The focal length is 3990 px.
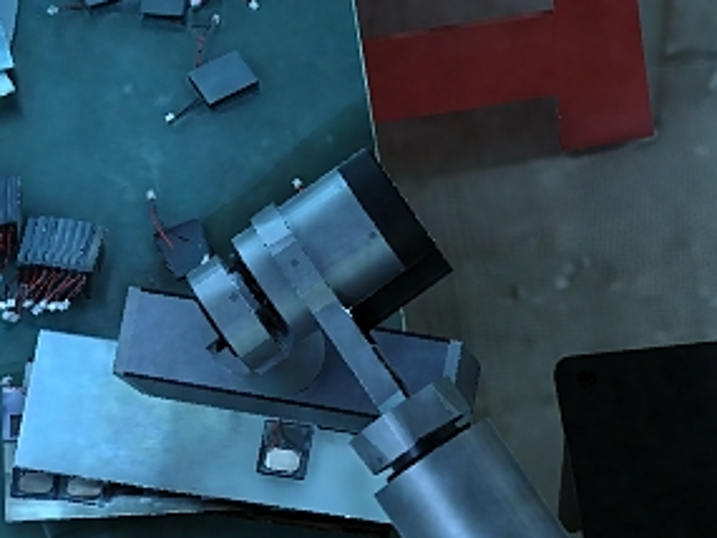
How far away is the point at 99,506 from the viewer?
202.4 cm

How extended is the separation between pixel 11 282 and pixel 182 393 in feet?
0.751

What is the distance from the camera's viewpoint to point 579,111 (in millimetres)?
3053

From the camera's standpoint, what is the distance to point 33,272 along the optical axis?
6.897 feet

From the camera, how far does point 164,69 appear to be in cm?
219.8

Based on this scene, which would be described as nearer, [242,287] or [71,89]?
[242,287]

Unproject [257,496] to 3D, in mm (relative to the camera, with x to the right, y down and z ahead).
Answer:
(-51, 115, 2019)

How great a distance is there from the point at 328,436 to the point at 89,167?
0.229 m

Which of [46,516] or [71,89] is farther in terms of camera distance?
[71,89]

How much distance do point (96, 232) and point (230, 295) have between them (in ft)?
1.361

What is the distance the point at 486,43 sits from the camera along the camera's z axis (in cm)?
297.5

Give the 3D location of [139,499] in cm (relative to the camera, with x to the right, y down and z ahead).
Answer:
(-11.1, 11.7, 202.3)

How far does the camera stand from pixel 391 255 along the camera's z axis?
170.5 cm

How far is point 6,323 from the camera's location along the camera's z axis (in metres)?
2.106

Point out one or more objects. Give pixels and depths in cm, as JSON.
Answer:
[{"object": "metal plate", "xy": [49, 499], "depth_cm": 202.6}]

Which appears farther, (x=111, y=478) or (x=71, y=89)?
(x=71, y=89)

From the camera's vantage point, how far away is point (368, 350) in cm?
170.2

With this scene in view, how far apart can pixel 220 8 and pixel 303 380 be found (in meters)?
0.452
